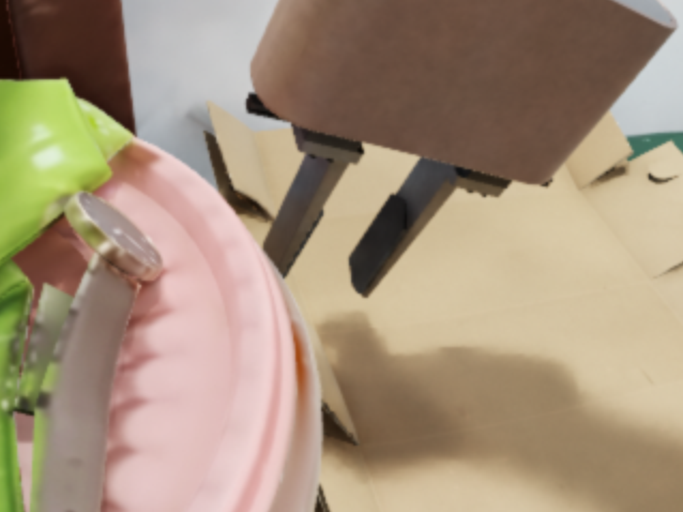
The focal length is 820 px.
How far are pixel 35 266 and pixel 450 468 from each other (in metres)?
0.24

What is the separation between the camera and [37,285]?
26.0 cm

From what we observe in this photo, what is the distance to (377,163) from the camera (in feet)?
1.98

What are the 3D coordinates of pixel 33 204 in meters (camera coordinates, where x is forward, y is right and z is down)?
(0.242, -0.096, -0.017)

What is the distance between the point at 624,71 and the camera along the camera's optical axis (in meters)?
0.31

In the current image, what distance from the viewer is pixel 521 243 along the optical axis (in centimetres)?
56.2

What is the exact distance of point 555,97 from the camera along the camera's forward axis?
0.31 meters

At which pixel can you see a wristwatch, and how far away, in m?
(52,367), 0.212 m

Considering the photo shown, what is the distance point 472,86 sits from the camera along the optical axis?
302 mm

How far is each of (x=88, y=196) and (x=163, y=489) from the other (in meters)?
0.10

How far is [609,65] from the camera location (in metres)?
0.30

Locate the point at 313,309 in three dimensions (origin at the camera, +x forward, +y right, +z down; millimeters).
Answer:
(497, -17, 33)

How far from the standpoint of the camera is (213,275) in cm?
26.5
